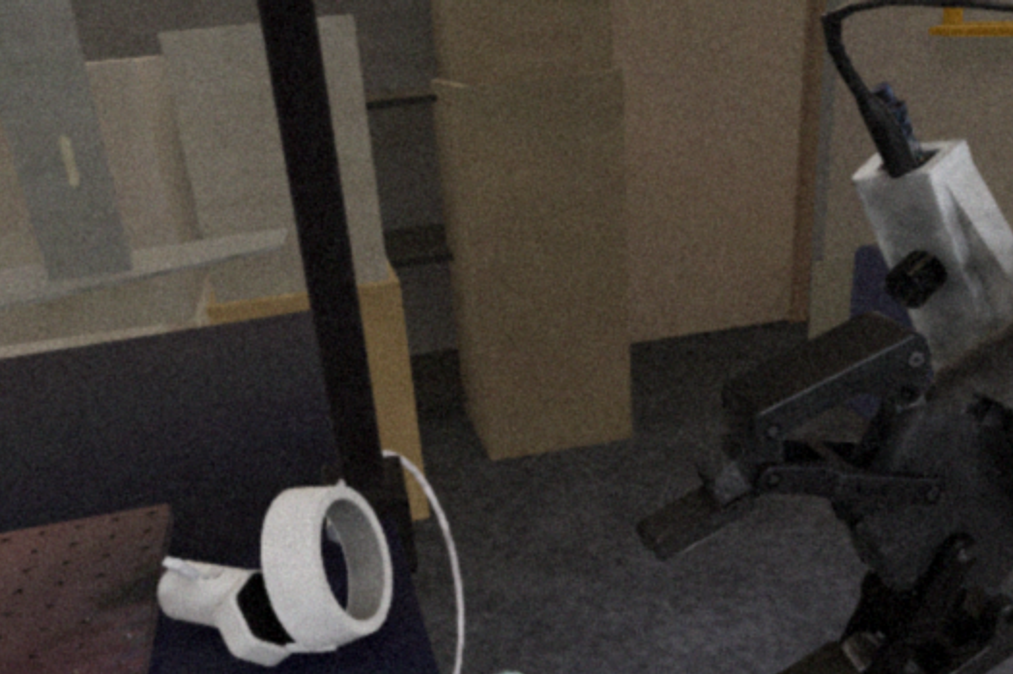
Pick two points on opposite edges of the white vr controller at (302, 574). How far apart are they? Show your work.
Physical size ≈ 11.1 cm
Opposite edges: (205, 623), (384, 534)
Apparent size = √((384 − 205)² + (623 − 534)²) = 200 px
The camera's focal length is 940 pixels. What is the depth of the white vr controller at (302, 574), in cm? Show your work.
Depth = focal length × physical size / apparent size = 940 × 11.1 / 200 = 52.2 cm
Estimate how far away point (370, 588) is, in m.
0.541
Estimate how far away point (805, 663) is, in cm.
35.6
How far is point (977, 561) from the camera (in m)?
0.323
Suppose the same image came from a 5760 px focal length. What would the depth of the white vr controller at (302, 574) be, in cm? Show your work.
Depth = focal length × physical size / apparent size = 5760 × 11.1 / 200 = 319.7 cm
